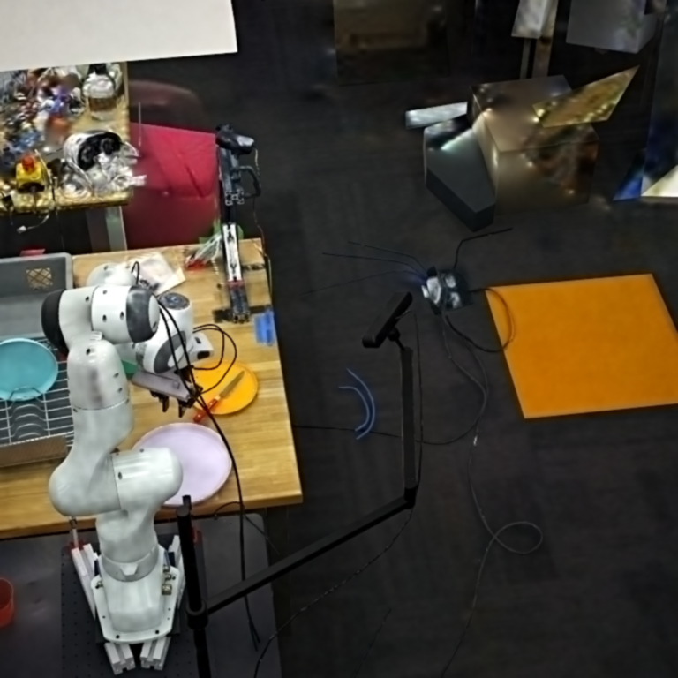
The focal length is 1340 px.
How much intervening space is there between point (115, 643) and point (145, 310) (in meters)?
0.729

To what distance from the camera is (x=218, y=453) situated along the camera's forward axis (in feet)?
10.432

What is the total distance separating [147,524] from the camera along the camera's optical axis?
2.621 meters

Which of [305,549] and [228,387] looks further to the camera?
[228,387]

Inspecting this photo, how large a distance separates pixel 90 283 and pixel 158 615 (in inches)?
27.26

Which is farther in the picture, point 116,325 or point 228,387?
point 228,387

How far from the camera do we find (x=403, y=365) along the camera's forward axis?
274.5 cm

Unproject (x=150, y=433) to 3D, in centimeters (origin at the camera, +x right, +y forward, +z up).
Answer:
(-45.2, 320.1, -22.5)

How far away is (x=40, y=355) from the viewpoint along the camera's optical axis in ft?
10.508

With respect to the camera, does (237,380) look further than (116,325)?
Yes

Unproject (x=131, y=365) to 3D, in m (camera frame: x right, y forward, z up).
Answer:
(-0.523, 3.376, -0.068)

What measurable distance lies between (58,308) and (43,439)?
2.243 ft

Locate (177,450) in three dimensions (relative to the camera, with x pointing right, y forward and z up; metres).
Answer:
(-0.384, 3.185, -0.266)

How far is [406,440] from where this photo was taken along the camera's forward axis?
102.64 inches

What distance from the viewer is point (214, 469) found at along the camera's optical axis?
3146 mm

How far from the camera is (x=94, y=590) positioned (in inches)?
109.61

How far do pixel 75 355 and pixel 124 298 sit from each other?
13.7 centimetres

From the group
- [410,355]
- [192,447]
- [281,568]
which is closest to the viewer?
[281,568]

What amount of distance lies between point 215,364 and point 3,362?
1.716 ft

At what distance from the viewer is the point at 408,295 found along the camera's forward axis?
108.98 inches

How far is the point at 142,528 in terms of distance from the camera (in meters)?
2.613

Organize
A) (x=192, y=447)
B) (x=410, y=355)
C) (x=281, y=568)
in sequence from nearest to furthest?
(x=281, y=568) < (x=410, y=355) < (x=192, y=447)

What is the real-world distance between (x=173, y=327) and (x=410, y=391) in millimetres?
546
